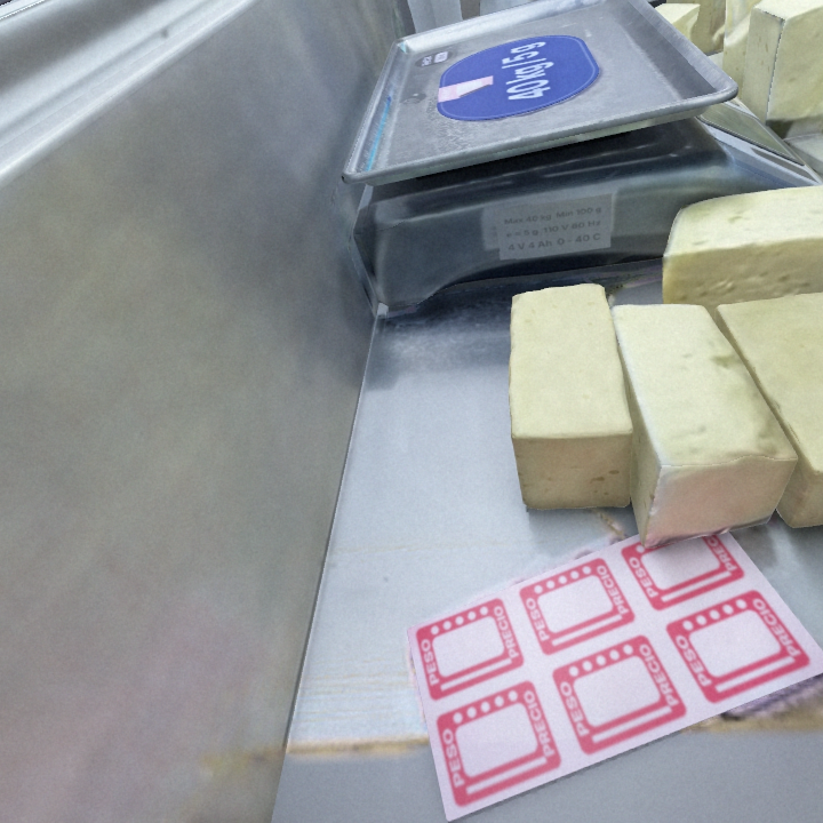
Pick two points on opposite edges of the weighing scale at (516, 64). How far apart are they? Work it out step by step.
True span ≈ 24.7 cm
Opposite edges: (364, 113), (691, 42)
Span in the image = sqrt((691 - 364)^2 + (113 - 42)^2) = 335 px
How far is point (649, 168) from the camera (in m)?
0.313
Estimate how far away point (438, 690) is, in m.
0.221
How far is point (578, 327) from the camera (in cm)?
26.1
